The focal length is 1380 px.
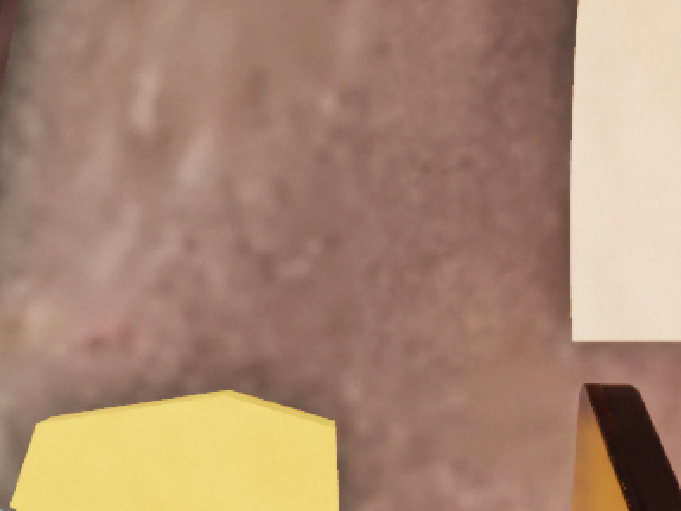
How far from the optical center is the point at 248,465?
1.027 feet

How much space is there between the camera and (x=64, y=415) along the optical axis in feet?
1.065

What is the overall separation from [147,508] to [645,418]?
7.00 inches

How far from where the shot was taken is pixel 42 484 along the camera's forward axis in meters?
0.311

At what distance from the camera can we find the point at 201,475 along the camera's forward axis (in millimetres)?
313

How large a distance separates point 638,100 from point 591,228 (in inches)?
1.25

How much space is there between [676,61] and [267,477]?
0.135 m

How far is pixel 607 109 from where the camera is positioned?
32.2 cm

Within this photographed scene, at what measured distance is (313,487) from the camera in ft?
1.030

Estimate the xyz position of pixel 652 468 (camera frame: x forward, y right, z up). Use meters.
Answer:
(0.148, 0.033, -0.023)

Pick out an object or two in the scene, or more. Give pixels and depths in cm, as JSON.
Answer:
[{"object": "beige curved sheet", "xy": [674, 21], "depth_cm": 31.8}]

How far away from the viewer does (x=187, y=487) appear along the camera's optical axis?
313 millimetres

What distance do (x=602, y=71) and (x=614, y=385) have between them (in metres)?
0.167

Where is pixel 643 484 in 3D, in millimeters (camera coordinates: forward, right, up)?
(145, 32, -24)

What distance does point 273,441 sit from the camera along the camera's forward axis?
1.026ft
